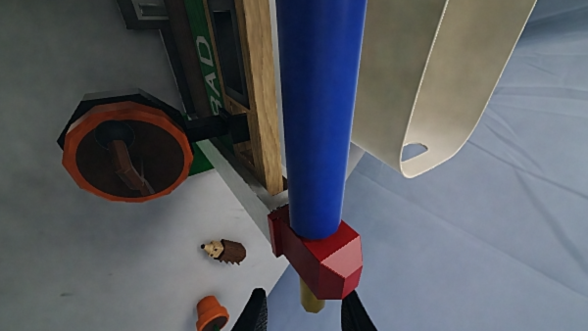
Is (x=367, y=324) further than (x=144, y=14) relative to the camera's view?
No

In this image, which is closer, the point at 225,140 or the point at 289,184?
the point at 289,184

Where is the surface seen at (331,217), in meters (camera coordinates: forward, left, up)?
(0.084, -0.015, -0.021)

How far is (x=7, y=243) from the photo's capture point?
0.195 m

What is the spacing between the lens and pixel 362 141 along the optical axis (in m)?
0.251

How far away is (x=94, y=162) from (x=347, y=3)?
10.9 centimetres

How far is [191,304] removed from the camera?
13.57 inches

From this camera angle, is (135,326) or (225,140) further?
(135,326)

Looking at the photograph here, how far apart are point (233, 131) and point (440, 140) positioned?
303 mm

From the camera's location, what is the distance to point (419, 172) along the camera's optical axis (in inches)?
9.93

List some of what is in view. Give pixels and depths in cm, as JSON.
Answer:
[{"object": "trellis", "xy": [249, 40], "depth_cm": 8.3}, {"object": "orange plant pot", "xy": [110, 168], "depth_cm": 9.9}, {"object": "post cap", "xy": [332, 258], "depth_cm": 8.3}, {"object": "plank", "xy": [191, 1], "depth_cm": 12.4}, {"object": "pot holder", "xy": [235, 124], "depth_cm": 12.8}]

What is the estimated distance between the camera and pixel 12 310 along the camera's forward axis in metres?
0.217

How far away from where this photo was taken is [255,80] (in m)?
0.091

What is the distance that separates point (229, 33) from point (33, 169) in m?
0.198

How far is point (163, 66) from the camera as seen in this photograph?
0.663 feet

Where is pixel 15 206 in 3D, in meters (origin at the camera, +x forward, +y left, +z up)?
(0.188, 0.219, -0.034)

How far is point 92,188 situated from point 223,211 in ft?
0.691

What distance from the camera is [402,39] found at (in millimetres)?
178
